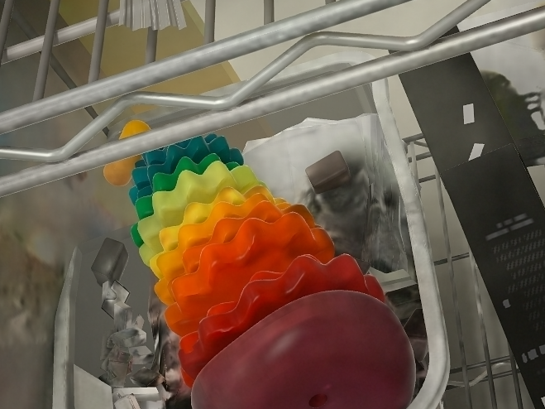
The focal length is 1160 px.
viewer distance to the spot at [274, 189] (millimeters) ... 988
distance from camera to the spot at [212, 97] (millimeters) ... 358
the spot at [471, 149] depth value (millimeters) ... 921
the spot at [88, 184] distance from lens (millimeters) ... 1048
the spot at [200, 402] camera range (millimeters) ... 751
